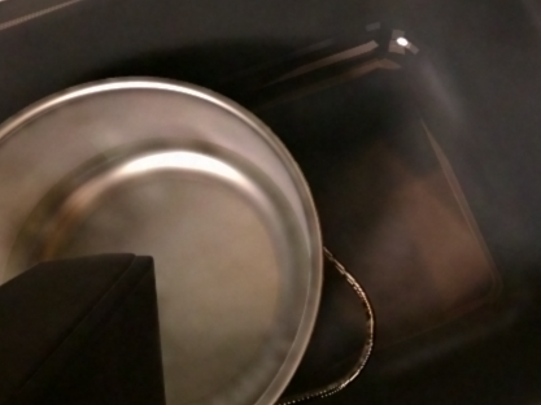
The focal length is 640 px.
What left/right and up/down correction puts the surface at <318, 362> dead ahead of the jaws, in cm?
1.2cm left, 9.4cm down

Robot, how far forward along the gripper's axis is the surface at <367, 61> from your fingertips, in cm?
about 19.6cm

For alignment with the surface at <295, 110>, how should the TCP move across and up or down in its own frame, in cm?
2.2cm left, 1.5cm down

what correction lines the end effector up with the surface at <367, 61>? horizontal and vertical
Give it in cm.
0.7cm right, 0.3cm up

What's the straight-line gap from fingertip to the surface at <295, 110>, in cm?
about 18.7cm

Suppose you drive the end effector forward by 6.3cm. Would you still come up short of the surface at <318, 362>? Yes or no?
yes

